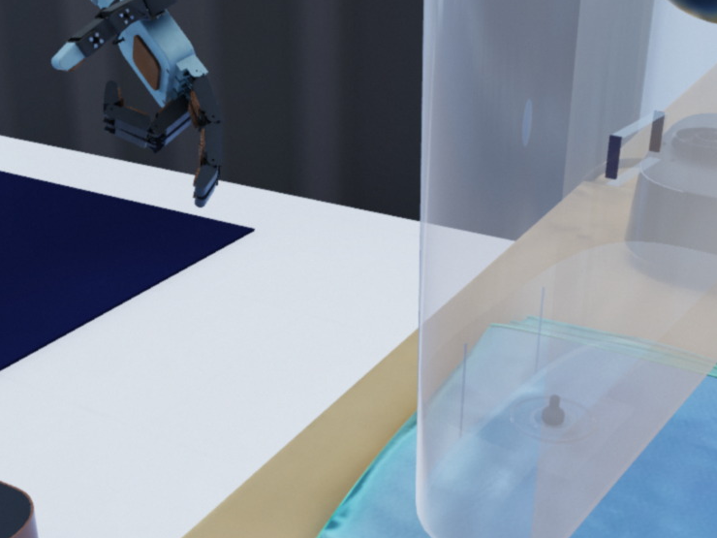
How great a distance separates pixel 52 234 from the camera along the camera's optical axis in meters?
2.764

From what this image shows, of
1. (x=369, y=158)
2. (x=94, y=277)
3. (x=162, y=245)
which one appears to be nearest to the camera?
(x=94, y=277)

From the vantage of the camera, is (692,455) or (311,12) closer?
(692,455)

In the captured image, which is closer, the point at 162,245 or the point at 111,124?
the point at 111,124

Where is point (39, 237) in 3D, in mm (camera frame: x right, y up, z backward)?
(-873, 87, -2744)

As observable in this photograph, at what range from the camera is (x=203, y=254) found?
2642mm

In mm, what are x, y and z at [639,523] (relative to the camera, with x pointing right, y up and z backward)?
(96, -87, -343)

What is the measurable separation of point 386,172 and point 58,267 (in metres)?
0.950

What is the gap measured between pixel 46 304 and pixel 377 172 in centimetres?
103.0

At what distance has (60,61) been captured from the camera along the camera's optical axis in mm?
912

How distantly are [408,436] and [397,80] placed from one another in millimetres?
2455

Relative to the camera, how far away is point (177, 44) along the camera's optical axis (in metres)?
0.978

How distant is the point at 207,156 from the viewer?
3.122 ft

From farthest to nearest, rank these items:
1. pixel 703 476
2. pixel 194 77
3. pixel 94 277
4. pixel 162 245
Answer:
pixel 162 245
pixel 94 277
pixel 194 77
pixel 703 476

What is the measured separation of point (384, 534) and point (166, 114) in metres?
0.748

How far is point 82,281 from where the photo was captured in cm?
247.9

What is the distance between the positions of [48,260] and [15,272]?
10.1cm

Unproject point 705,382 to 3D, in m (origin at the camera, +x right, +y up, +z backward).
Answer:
(0.149, -0.049, -0.431)

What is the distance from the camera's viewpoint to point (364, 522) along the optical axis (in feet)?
1.124

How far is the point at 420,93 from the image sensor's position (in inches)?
108.32

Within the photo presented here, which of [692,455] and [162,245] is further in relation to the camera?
[162,245]

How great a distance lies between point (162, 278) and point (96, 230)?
402mm

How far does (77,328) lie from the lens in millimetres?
2264
